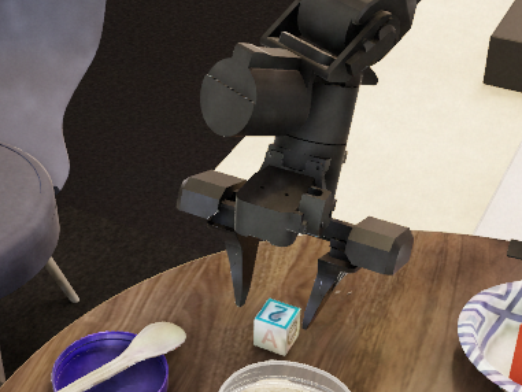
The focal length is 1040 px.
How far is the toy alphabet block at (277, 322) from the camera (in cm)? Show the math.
Physical span: about 4.2 cm
Opposite edges: (268, 350), (284, 303)
Span in pixels = sqrt((284 - 268)^2 + (350 - 303)^2) = 50 px
Depth = focal length * physical span / span in pixels = 1040 * 4.2 / 50 = 87.4 cm
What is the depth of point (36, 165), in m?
2.248
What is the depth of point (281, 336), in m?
0.859
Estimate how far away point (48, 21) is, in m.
2.494
